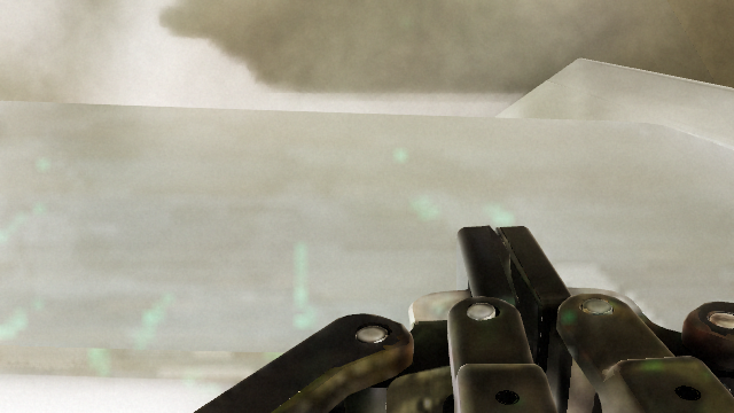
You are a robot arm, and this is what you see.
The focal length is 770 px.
State the lateral offset of the spot at pixel <157, 130> with respect to the gripper tips.
Answer:
left: 142 mm
Right or left: which way to slide the gripper toward the spot at pixel <721, 258>?
Answer:
right
find the forward offset of the spot at pixel <157, 130> from the fingertips along the gripper's pointing direction
Answer:
278 mm
The spot at pixel <344, 234>, left of the hand or right of it?
Answer:
left
how far do the fingers have to go forward to get to the spot at pixel <721, 258>
Answer:
58 mm
How far forward must the end effector still travel before its fingertips draw level with the spot at pixel <344, 234>?
Answer:
74 mm
